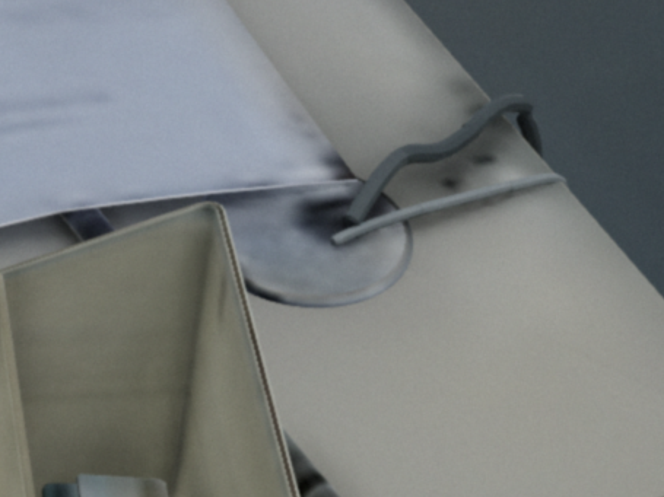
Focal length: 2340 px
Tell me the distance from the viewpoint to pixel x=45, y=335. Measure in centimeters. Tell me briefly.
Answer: It's 64.0 cm away.
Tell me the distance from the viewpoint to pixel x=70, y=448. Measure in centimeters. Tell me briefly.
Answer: It's 66.9 cm away.
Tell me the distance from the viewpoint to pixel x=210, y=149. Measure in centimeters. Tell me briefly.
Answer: It's 82.1 cm away.
